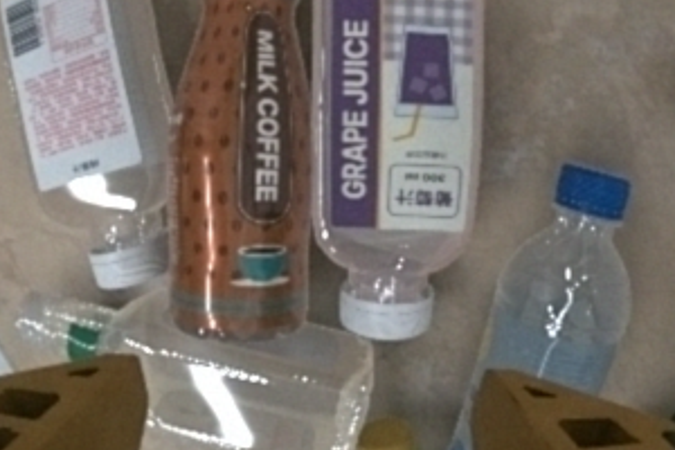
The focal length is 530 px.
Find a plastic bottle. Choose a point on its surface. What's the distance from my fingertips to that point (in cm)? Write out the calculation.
Where the fingertips would meet: at (310, 385), depth: about 9.6 cm
Plastic bottle: at (406, 228), depth: about 19.9 cm
Forward = object depth - fingertip depth = 19.9 - 9.6 = 10.3 cm
Right of the fingertips: about 3.6 cm
Down from the fingertips: about -3.4 cm
Distance = sqrt(forward^2 + right^2 + down^2) = sqrt(10.3^2 + 3.6^2 + (-3.4)^2) = 11.4 cm
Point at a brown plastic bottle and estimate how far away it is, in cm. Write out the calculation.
Pixel: (223, 210)
Opposite edges: (169, 133), (309, 133)
Size in the image = 309 - 169 = 140 px
Physical size: about 5.3 cm
Depth = focal length * physical size / size in the image = 530 * 5.3 / 140 = 20.1 cm
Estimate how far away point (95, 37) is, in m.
0.187
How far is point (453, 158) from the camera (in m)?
0.191
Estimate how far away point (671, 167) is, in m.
0.221
